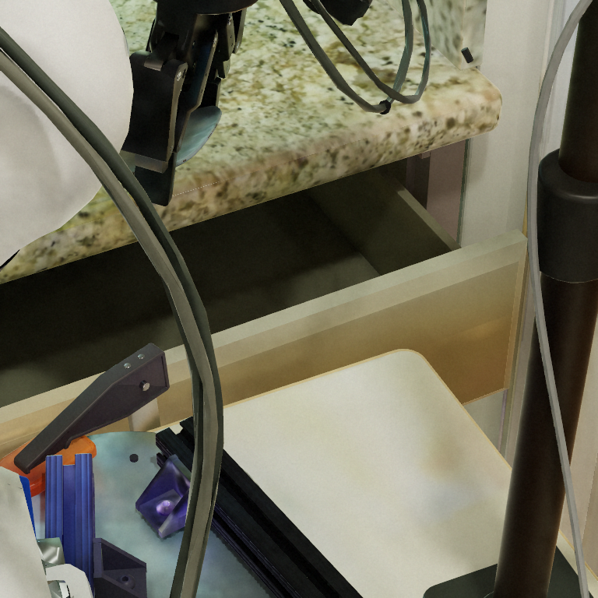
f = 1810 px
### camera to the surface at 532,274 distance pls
~755 mm

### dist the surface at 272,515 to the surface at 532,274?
~243 mm

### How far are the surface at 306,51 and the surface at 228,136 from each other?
~115 mm

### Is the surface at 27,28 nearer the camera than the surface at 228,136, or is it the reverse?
the surface at 27,28

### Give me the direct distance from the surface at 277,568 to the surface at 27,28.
~400 mm

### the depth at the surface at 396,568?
~960 mm

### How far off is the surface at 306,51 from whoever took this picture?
~1277 mm

